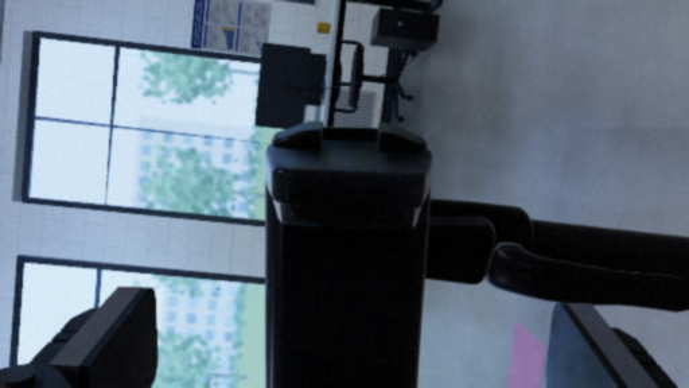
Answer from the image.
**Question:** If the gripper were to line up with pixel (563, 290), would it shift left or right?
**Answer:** right

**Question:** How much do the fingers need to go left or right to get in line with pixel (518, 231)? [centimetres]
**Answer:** 5.0 right

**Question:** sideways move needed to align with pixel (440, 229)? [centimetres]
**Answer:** 2.5 right

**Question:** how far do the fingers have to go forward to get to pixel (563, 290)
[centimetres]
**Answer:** 3.8

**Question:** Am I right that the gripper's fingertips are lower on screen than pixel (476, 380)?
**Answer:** no

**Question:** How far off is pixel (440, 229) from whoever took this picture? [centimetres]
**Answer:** 19.9

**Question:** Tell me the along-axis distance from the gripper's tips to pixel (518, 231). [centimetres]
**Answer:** 5.8

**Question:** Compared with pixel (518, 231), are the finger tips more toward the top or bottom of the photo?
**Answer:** bottom

